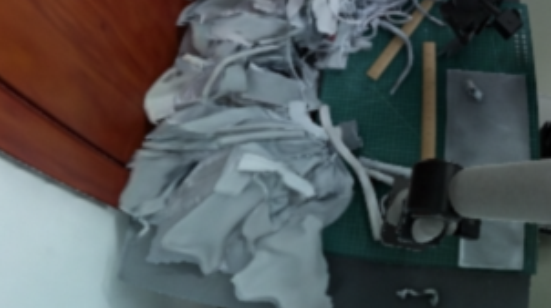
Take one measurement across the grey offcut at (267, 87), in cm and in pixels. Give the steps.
Real size ≈ 11.8 cm
Edges: (246, 82), (302, 95)
Size in pixels = √((302 - 246)² + (95 - 82)²) = 57 px
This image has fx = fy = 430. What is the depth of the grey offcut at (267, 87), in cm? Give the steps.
Distance = focal length · real size / size in pixels = 430 · 11.8 / 57 = 89.0 cm
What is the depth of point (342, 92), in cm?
87.7
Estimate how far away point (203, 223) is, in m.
0.765
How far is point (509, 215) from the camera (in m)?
0.369
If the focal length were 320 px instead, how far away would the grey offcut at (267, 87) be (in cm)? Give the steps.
Distance = focal length · real size / size in pixels = 320 · 11.8 / 57 = 66.2 cm
